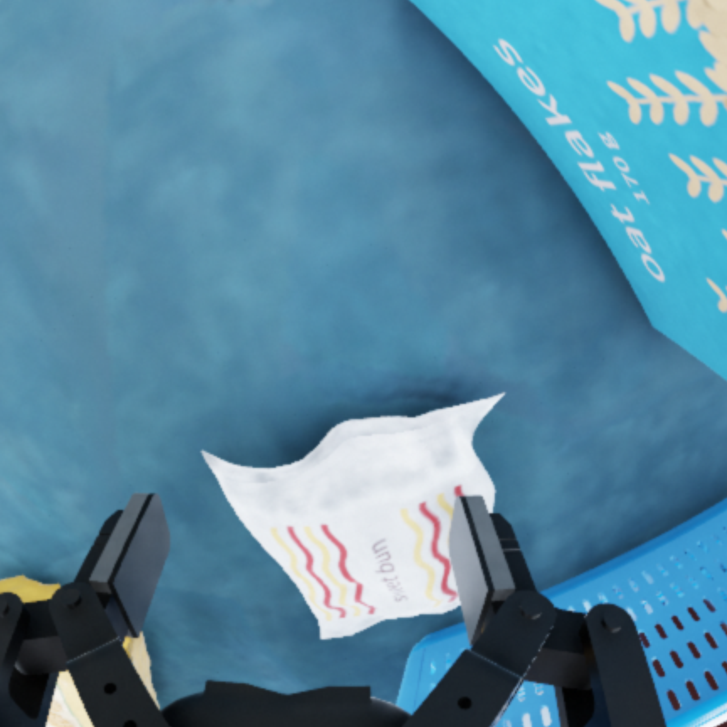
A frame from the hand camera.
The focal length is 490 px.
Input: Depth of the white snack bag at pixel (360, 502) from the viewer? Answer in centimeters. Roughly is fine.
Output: 15 centimeters
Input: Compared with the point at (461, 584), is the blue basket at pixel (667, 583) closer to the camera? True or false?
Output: False
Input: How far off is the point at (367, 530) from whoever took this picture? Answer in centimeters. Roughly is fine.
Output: 15 centimeters
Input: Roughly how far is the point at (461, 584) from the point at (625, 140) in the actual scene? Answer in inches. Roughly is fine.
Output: 5 inches
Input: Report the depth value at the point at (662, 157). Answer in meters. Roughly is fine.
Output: 0.08 meters
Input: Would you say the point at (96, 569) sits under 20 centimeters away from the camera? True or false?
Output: True
